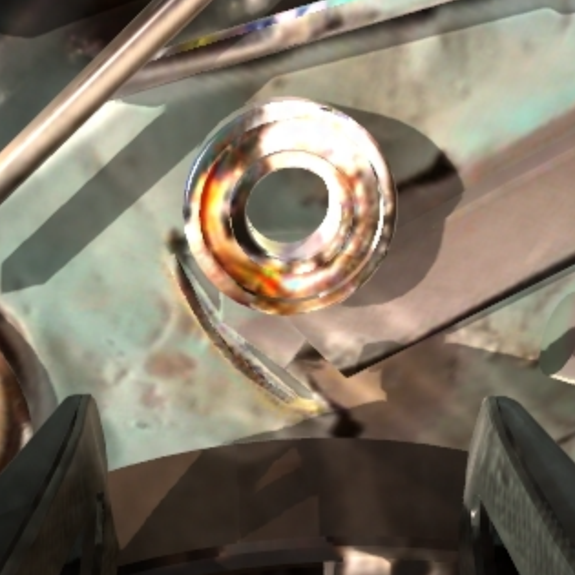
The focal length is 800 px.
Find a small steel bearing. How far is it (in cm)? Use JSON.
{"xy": [320, 272], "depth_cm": 12.8}
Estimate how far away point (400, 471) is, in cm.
12.2
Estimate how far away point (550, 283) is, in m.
0.151
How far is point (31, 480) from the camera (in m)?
0.083
